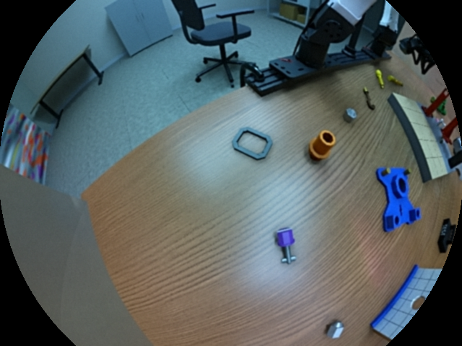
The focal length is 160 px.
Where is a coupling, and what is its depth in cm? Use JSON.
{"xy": [318, 146], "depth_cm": 19.8}
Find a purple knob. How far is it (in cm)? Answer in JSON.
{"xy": [283, 236], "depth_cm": 17.6}
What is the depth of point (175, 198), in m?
0.230
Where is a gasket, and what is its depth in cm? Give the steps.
Location: (267, 146)
Opposite edges: (236, 135), (269, 151)
Size in the image = sqrt((269 - 236)^2 + (151 - 135)^2) = 37 px
Real size ≈ 5.8 cm
Distance from the camera = focal length * real size / size in the image = 160 * 5.8 / 37 = 25.1 cm
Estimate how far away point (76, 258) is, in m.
0.143
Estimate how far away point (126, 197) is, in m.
0.238
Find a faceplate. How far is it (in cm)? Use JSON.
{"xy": [394, 210], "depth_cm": 17.3}
